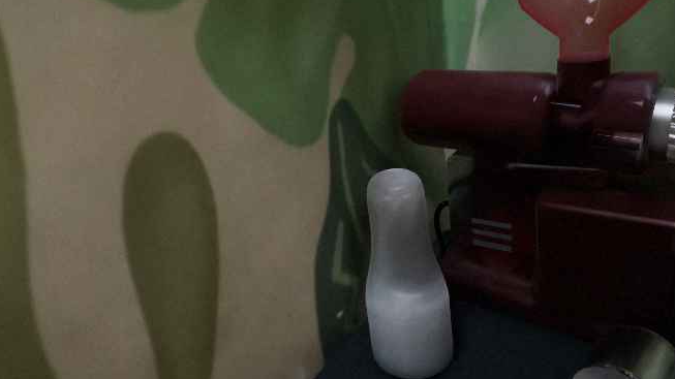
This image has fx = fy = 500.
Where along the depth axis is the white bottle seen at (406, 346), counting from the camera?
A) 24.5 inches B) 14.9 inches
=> B) 14.9 inches
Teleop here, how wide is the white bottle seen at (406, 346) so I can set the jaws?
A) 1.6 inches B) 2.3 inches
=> B) 2.3 inches
